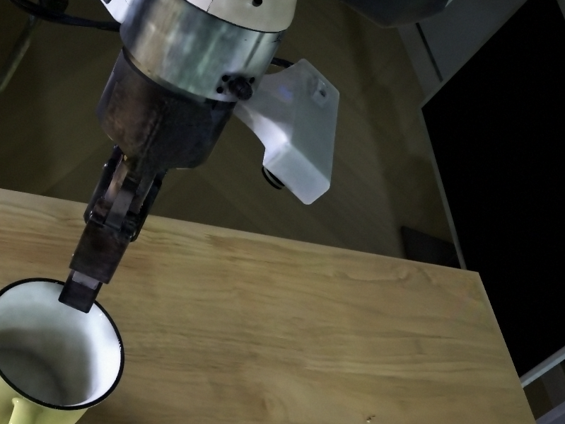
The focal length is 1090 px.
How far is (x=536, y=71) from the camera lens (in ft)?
6.821

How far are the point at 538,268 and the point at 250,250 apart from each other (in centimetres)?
108.3

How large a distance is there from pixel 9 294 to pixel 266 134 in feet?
0.682

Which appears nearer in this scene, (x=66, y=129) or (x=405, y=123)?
(x=66, y=129)

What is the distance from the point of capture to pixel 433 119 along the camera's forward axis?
2315 millimetres

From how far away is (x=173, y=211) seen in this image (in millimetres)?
1979

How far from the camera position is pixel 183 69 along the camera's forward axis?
1.959 ft

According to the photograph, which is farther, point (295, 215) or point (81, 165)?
point (295, 215)

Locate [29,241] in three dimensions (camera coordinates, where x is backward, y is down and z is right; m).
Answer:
(-0.839, 0.022, -0.195)

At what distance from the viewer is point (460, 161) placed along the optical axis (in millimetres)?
2201

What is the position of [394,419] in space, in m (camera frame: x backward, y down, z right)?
(-0.947, 0.180, 0.097)

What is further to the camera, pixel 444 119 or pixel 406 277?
pixel 444 119

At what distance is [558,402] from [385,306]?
1.339 metres

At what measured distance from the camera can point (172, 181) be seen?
2025 millimetres

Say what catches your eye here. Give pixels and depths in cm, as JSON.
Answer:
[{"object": "yellow enamel cup", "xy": [12, 385], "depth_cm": 65.2}]

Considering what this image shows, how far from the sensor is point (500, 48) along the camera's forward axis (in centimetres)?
218.7

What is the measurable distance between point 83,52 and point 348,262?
1205mm

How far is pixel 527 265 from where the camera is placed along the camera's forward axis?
1.965 metres
